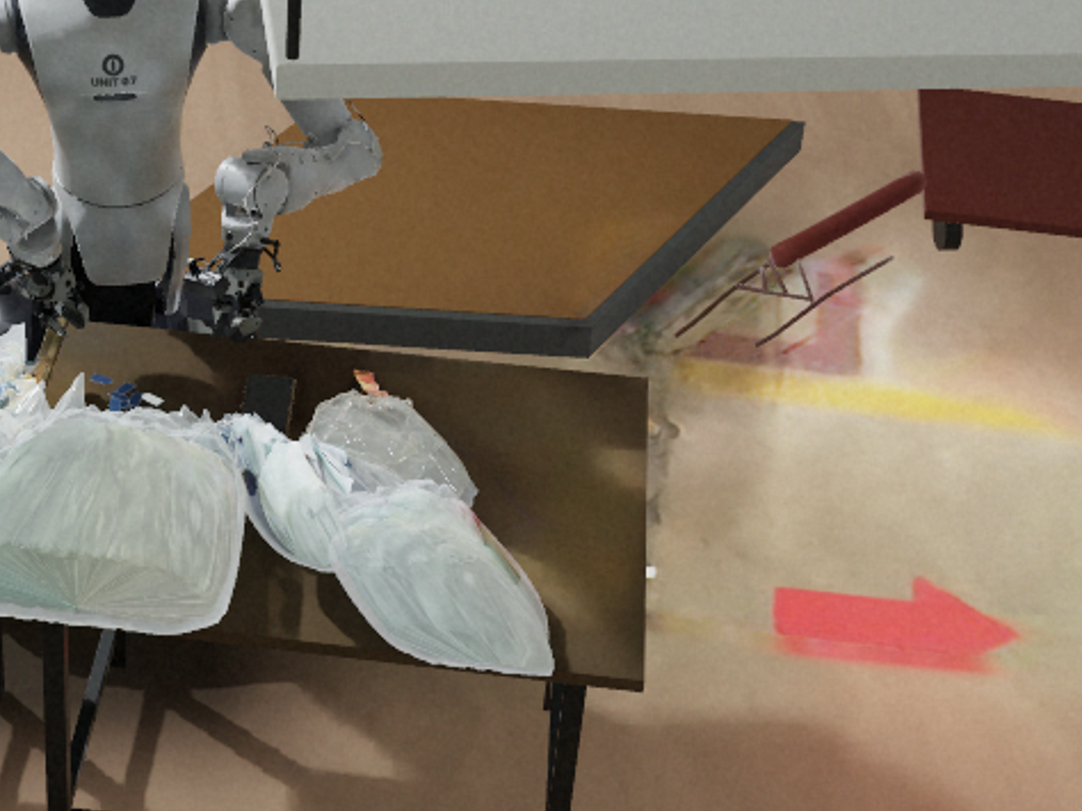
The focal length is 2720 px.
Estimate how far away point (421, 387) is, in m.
4.65
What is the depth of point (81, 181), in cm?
465.9
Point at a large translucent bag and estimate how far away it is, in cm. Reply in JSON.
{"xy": [122, 480], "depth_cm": 411.4}
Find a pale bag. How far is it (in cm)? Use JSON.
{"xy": [398, 551], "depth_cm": 411.2}
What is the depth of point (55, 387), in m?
4.57
